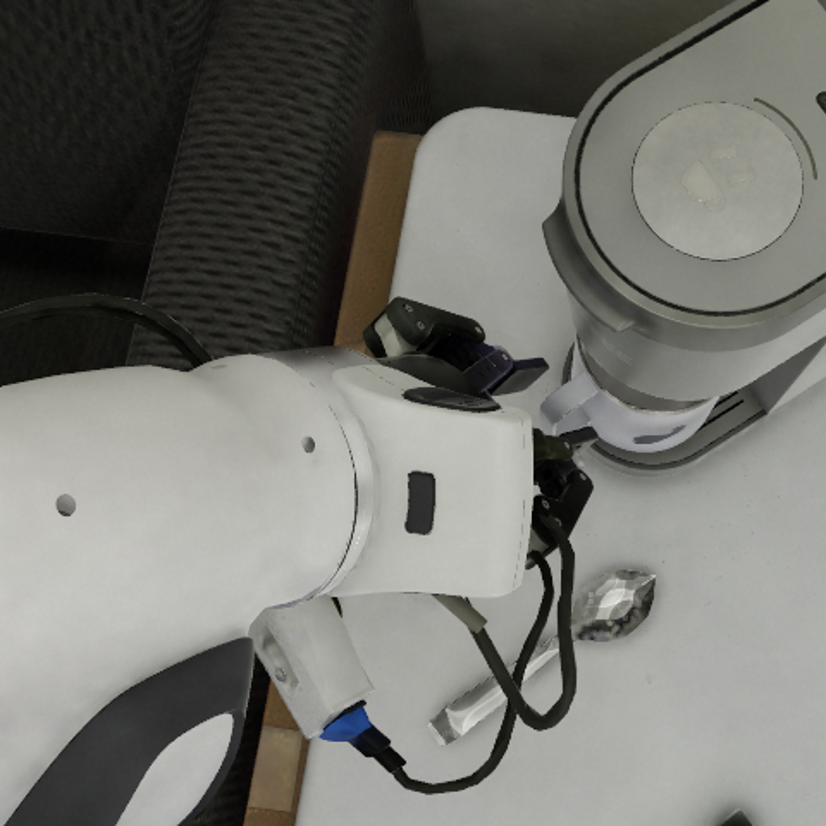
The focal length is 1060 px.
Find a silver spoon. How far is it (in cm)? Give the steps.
Location: (611, 603)
Edges: (613, 571), (613, 639)
Span in the image = 639 − 571 = 68 px
Physical span ≈ 4.0 cm
Distance = focal length × physical span ÷ span in the image = 1060 × 4.0 ÷ 68 = 62.4 cm
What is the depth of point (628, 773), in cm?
62.0
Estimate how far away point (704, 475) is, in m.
0.66
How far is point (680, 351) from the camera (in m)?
0.40
